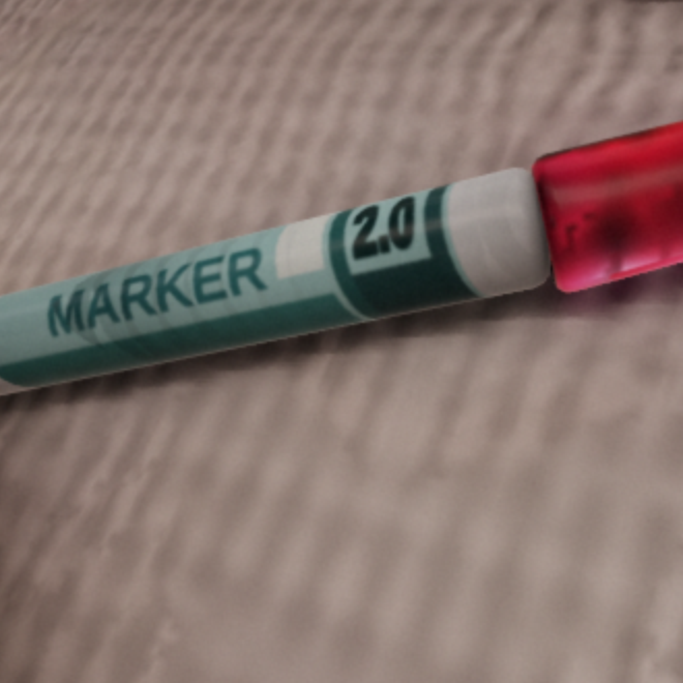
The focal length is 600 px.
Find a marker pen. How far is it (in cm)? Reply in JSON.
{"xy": [354, 245], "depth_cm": 8.0}
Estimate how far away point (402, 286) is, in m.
0.08
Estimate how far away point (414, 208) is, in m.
0.08
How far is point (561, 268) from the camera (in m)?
0.07
